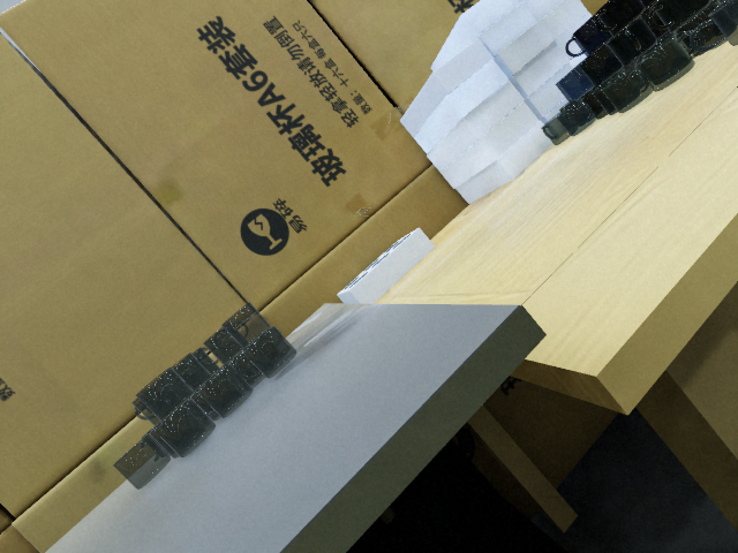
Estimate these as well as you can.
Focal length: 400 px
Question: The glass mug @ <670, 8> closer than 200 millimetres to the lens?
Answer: no

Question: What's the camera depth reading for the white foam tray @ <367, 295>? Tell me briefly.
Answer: Estimated at 830 millimetres.

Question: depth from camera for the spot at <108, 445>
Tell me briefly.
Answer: 851 millimetres or so.

